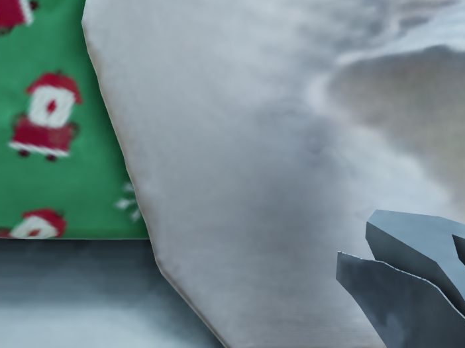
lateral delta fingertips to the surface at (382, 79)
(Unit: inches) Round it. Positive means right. +2
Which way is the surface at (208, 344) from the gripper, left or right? right
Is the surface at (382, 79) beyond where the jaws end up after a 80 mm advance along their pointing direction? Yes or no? No.
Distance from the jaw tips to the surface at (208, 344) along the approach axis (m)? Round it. 0.05
